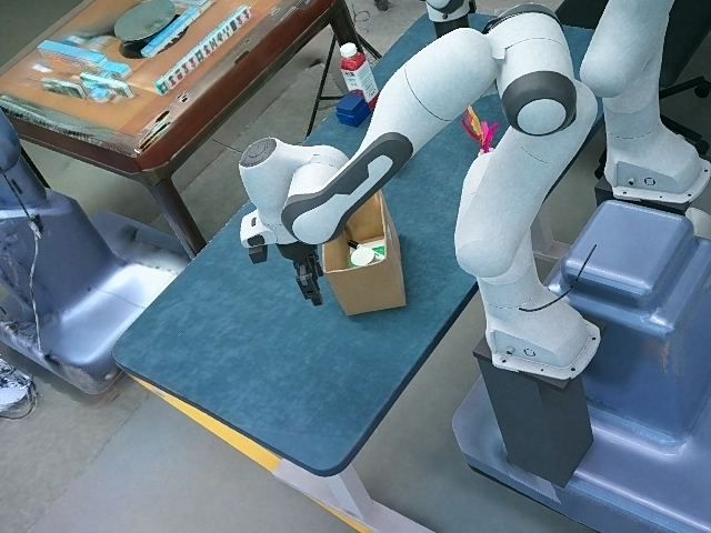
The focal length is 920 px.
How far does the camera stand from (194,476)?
278.3cm

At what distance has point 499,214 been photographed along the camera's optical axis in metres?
1.50

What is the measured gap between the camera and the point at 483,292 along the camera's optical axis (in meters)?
1.71

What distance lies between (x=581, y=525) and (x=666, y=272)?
0.82 m

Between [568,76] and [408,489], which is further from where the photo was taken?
[408,489]

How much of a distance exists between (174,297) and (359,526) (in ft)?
2.71

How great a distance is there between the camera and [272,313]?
208.2 cm

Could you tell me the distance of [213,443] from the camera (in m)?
2.85

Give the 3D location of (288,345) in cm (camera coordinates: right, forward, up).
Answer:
(-14.6, 200.2, -17.2)

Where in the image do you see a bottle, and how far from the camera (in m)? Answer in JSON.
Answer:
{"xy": [357, 71], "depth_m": 2.410}

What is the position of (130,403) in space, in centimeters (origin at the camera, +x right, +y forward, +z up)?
(-74.6, 306.5, -45.5)

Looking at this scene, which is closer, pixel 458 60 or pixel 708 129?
pixel 458 60

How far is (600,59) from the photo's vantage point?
1734 millimetres

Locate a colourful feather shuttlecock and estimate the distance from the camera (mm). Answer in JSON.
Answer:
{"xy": [484, 131], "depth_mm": 2217}

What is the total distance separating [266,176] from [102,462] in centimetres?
175.2

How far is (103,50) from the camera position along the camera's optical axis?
3.19 meters

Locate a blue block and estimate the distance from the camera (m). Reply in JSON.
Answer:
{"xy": [353, 109], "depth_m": 2.434}

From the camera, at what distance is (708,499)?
1.96 m

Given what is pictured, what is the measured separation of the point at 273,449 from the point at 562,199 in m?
1.67
